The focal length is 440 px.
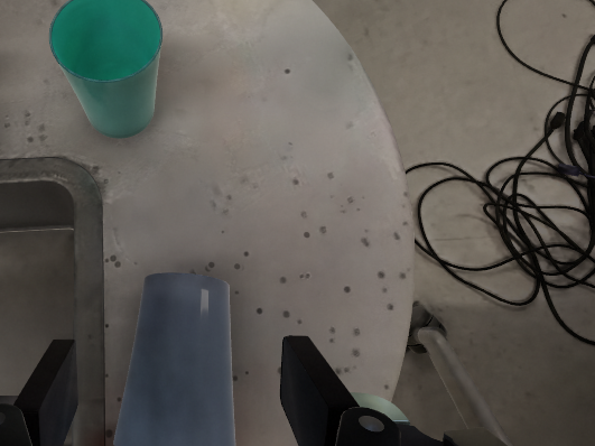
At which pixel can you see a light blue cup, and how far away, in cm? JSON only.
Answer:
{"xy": [176, 317], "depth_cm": 16.9}

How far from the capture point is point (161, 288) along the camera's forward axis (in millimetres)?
173

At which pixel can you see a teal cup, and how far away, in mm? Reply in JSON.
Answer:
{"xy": [109, 65], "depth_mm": 208}

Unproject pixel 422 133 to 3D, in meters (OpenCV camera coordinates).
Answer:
(0.209, -0.188, 0.964)

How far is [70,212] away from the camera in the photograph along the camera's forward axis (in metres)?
0.236

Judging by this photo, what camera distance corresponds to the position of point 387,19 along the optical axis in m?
1.012

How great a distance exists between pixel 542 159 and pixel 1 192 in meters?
1.023

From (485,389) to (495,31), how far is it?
730 millimetres

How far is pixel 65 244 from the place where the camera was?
0.838 feet

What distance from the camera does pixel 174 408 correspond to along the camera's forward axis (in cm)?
15.7

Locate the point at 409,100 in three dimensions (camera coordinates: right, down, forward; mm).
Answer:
(190, -261, 975)

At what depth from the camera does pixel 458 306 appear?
89.5 cm

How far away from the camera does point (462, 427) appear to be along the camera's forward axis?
0.845 meters

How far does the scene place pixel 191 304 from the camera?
17.2 centimetres
